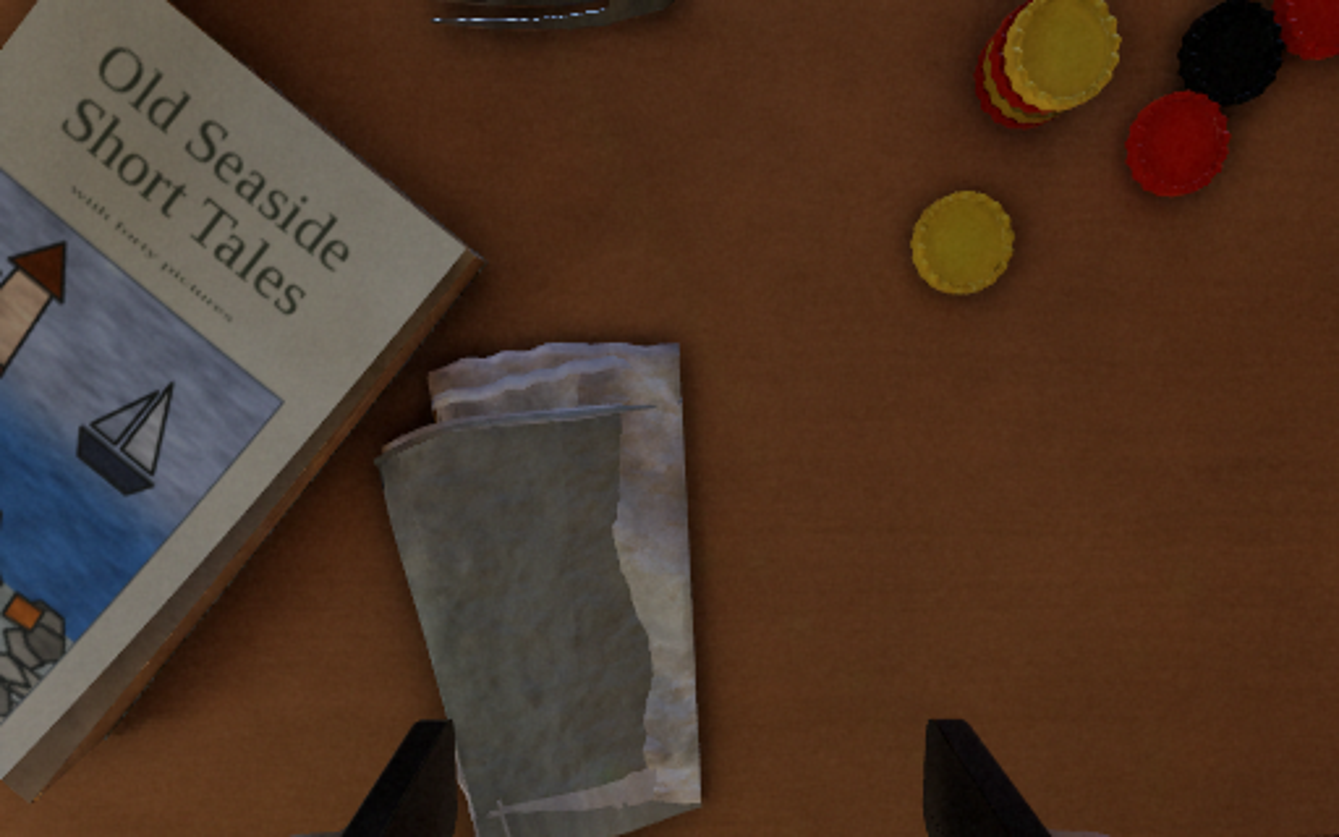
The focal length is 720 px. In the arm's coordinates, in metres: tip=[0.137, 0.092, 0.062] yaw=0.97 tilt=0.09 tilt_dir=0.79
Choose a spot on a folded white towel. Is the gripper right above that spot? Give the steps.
Folded white towel: at (492, 527)
Going straight down, the gripper lands at: (656, 575)
Gap right in the image ≈ -0.051 m
Gap up in the image ≈ 0.017 m
Image right, in the arm's axes = (cos(yaw), sin(yaw)) = (cos(0.97), sin(0.97)) = (0.565, 0.825)
Image up, in the arm's axes = (-sin(yaw), cos(yaw)) = (-0.825, 0.565)
Move = gap right × image right + gap up × image up = -0.051 × (0.565, 0.825) + 0.017 × (-0.825, 0.565) = (-0.043, -0.032) m
Target = tip + move = (0.137, 0.092) + (-0.043, -0.032) = (0.094, 0.060) m
Length of the move = √((-0.043)² + (-0.032)²) = 0.054 m
Lined up (within 0.02 m)? 0.054 ≥ 0.02, so no
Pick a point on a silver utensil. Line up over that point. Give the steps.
Silver utensil: at (540, 24)
Going straight down, the gripper lands at: (656, 575)
Gap right in the image ≈ -0.033 m
Gap up in the image ≈ 0.167 m
Image right, in the arm's axes = (cos(yaw), sin(yaw)) = (cos(0.97), sin(0.97)) = (0.565, 0.825)
Image up, in the arm's axes = (-sin(yaw), cos(yaw)) = (-0.825, 0.565)
Move = gap right × image right + gap up × image up = -0.033 × (0.565, 0.825) + 0.167 × (-0.825, 0.565) = (-0.156, 0.067) m
Target = tip + move = (0.137, 0.092) + (-0.156, 0.067) = (-0.019, 0.159) m
Length of the move = √((-0.156)² + 0.067²) = 0.170 m
Lined up before the move (within 0.02 m)? 0.170 ≥ 0.02, so no
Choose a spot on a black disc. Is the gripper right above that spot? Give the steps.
Black disc: at (1217, 40)
Going straight down, the gripper lands at: (656, 575)
Gap right in the image ≈ 0.181 m
Gap up in the image ≈ 0.170 m
Image right, in the arm's axes = (cos(yaw), sin(yaw)) = (cos(0.97), sin(0.97)) = (0.565, 0.825)
Image up, in the arm's axes = (-sin(yaw), cos(yaw)) = (-0.825, 0.565)
Move = gap right × image right + gap up × image up = 0.181 × (0.565, 0.825) + 0.170 × (-0.825, 0.565) = (-0.038, 0.245) m
Target = tip + move = (0.137, 0.092) + (-0.038, 0.245) = (0.099, 0.337) m
Length of the move = √((-0.038)² + 0.245²) = 0.248 m
Lined up (within 0.02 m)? 0.248 ≥ 0.02, so no
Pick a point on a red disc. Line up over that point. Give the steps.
Red disc: at (1180, 153)
Going straight down, the gripper lands at: (656, 575)
Gap right in the image ≈ 0.172 m
Gap up in the image ≈ 0.136 m
Image right, in the arm's axes = (cos(yaw), sin(yaw)) = (cos(0.97), sin(0.97)) = (0.565, 0.825)
Image up, in the arm's axes = (-sin(yaw), cos(yaw)) = (-0.825, 0.565)
Move = gap right × image right + gap up × image up = 0.172 × (0.565, 0.825) + 0.136 × (-0.825, 0.565) = (-0.015, 0.219) m
Target = tip + move = (0.137, 0.092) + (-0.015, 0.219) = (0.122, 0.311) m
Length of the move = √((-0.015)² + 0.219²) = 0.220 m
Lined up before the move (within 0.02 m)? 0.220 ≥ 0.02, so no
